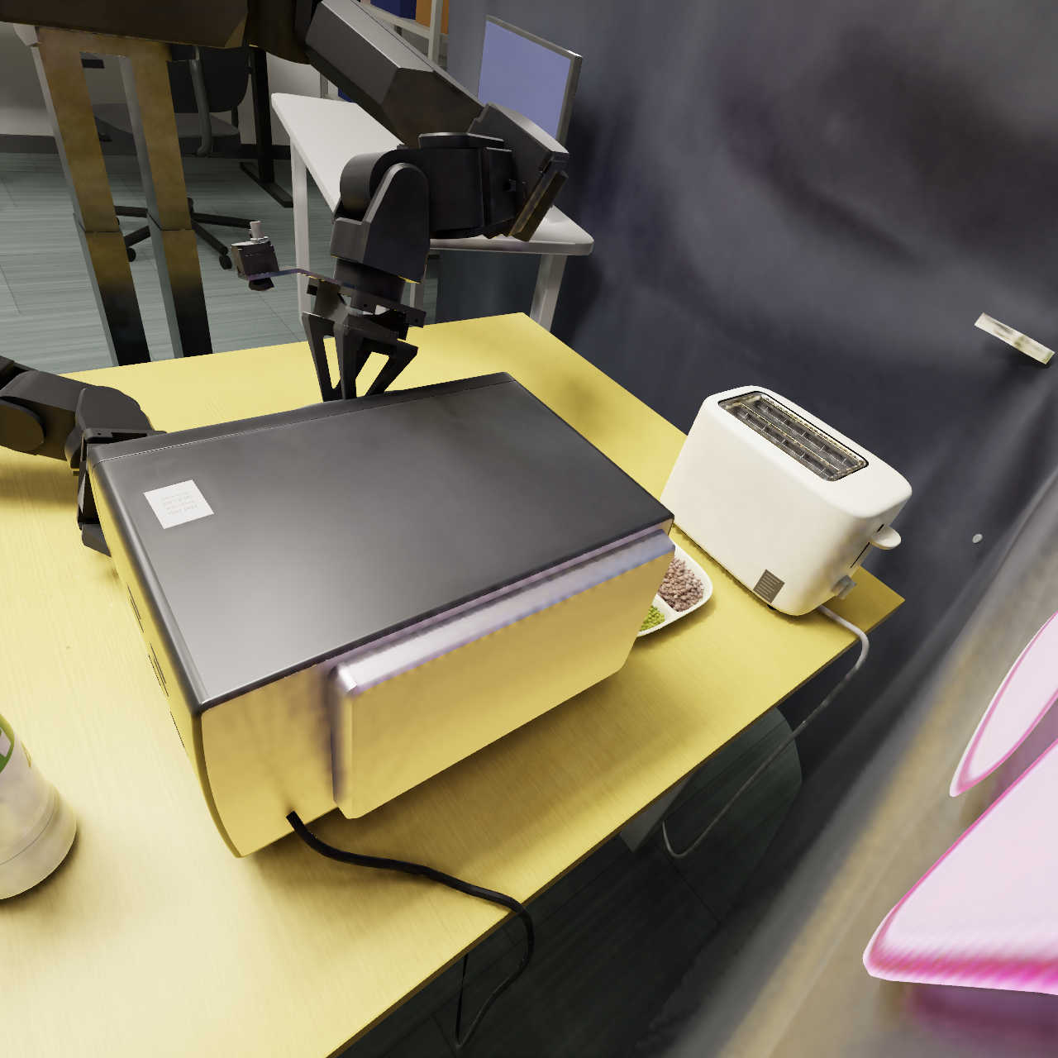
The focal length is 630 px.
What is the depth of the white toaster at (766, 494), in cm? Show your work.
Actual size ~ 22.7 cm
Edge pixels: (685, 440), (863, 559)
Size in the image = sqrt((863 - 685)**2 + (559 - 440)**2) = 214 px
Distance from the camera = focal length * actual size / size in the image = 630 * 22.7 / 214 = 66.8 cm
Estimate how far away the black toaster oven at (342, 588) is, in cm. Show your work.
Actual size ~ 33.9 cm
Edge pixels: (150, 660), (633, 479)
Size in the image = sqrt((633 - 150)**2 + (660 - 479)**2) = 516 px
Distance from the camera = focal length * actual size / size in the image = 630 * 33.9 / 516 = 41.4 cm
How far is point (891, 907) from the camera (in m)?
0.197
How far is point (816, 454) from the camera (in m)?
0.667
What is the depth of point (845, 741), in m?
1.228
